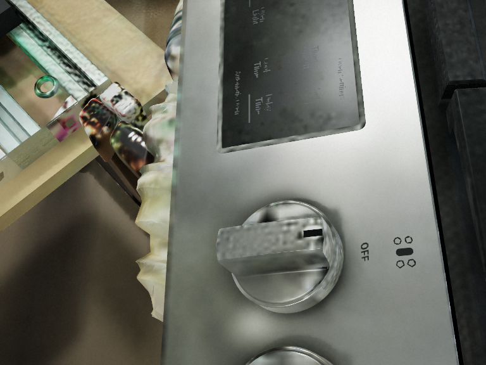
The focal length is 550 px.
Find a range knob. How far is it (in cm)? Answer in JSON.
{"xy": [304, 253], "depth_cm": 22.2}
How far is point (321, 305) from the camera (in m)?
0.25
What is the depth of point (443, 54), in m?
0.26
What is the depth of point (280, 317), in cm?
25.3
